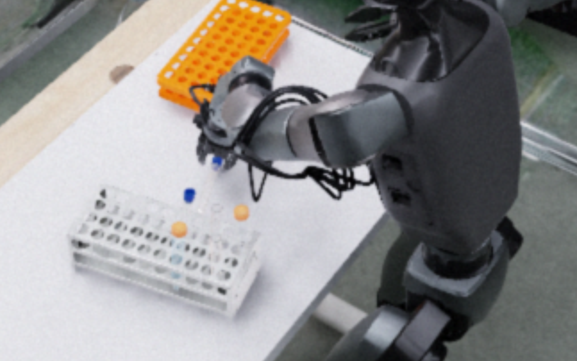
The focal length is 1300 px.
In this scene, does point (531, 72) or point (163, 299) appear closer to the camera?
point (163, 299)

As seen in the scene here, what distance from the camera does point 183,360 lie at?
1.721 meters

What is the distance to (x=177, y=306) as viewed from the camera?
1781 millimetres

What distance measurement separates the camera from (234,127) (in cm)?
159.5

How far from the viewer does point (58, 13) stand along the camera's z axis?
314.3 cm

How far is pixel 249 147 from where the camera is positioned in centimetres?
156.1

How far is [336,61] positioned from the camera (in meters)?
2.116

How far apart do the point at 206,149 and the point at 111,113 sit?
0.249 meters

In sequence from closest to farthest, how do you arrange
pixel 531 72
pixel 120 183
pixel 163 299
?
pixel 163 299 → pixel 120 183 → pixel 531 72

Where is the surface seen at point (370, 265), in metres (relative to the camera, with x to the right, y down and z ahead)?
(0.169, 0.175, 2.685)

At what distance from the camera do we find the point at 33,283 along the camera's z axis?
1803 millimetres

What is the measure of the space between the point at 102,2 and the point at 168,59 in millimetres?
1202

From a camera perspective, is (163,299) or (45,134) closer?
(163,299)

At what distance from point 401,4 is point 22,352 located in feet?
2.272

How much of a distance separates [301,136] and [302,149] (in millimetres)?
16

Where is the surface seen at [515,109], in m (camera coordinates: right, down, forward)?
(0.281, -0.087, 1.604)

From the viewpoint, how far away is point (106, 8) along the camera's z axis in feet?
10.627

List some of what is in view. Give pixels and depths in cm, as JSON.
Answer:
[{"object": "silver metal tube rack", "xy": [147, 251], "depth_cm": 182.5}, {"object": "orange plastic tube rack", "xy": [252, 29], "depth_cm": 213.6}]
